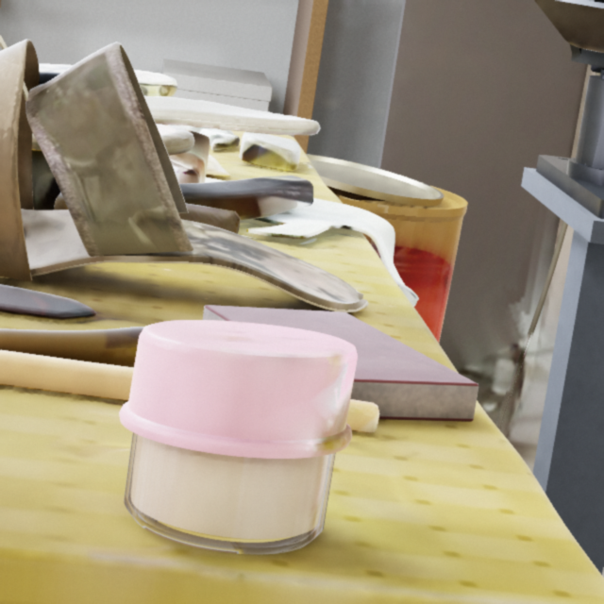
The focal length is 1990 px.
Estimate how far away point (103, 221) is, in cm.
75.2
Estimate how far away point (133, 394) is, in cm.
48.1
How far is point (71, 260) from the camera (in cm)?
76.0
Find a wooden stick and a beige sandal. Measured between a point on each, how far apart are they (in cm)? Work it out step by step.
Wooden stick: at (85, 379), depth: about 60.3 cm
Beige sandal: at (94, 150), depth: about 75.2 cm
Difference across the image: about 8.2 cm
Depth difference = 75.2 - 60.3 = 14.9 cm
Distance = sqrt(difference across the image^2 + depth difference^2) = sqrt(8.2^2 + 14.9^2) = 17.0 cm
